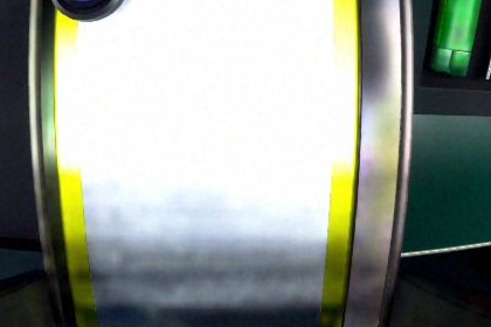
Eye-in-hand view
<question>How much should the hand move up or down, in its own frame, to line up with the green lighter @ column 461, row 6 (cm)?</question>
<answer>Up 8.9 cm</answer>
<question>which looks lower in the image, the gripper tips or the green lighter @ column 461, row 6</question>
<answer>The gripper tips</answer>
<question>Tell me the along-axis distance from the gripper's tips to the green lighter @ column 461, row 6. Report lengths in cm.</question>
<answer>8.1 cm</answer>
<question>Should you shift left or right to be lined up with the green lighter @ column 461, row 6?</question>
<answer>Right</answer>
